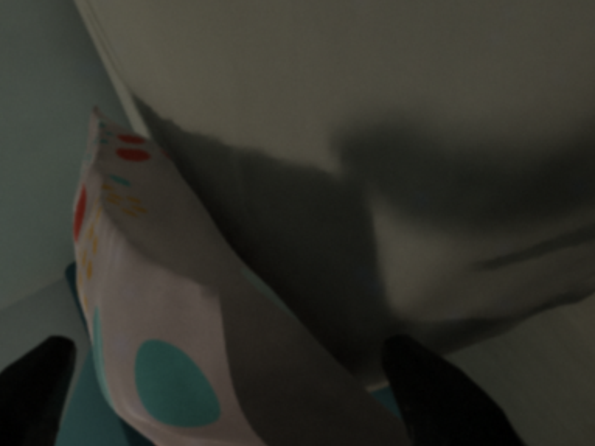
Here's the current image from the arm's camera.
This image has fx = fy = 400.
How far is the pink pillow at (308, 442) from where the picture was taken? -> Somewhere near 170 millimeters.
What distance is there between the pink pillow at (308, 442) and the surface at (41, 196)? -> Just about 1257 millimeters.
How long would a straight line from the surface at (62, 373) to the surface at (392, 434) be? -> 205 millimeters
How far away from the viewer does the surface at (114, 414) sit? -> Close to 1288 millimeters.
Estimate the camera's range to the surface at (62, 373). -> I'd say 86 millimeters.
